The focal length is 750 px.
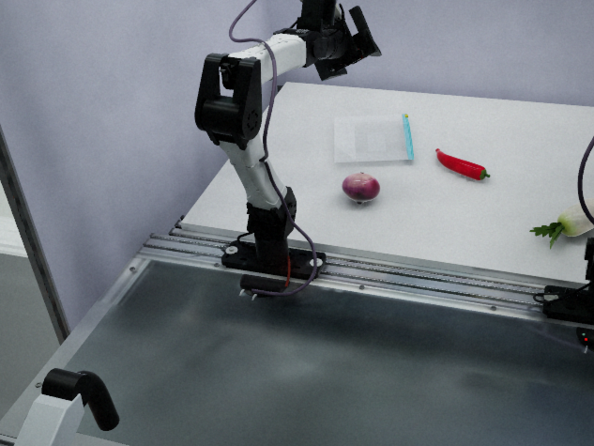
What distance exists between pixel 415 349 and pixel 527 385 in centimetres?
18.9

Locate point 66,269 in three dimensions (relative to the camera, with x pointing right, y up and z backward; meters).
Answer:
(-0.411, -0.082, -1.341)

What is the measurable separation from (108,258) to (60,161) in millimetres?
256

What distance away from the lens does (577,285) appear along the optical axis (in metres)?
1.39

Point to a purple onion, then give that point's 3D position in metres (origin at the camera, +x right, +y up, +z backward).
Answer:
(350,186), at (0.113, 0.078, -1.599)

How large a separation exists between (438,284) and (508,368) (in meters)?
0.24

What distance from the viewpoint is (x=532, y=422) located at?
1.13m

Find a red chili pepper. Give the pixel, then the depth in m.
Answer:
[445,159], 1.721 m

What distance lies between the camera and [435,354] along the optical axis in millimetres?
1261

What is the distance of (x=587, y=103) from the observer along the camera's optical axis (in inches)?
76.15

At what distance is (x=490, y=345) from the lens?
1268mm

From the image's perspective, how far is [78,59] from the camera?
4.246 ft

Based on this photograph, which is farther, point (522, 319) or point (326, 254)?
point (326, 254)

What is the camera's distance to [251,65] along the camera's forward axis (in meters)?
1.17

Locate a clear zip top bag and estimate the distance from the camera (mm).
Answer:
(357, 137), 1822 mm

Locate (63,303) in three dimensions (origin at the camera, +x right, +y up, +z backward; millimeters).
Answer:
(-417, -144, -1347)

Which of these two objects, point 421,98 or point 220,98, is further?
point 421,98

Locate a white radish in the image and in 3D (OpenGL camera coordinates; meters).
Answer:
(576, 218), at (0.541, 0.009, -1.460)

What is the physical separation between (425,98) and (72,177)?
105.2cm

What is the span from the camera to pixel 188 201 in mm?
1763

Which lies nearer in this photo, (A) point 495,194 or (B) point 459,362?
(B) point 459,362
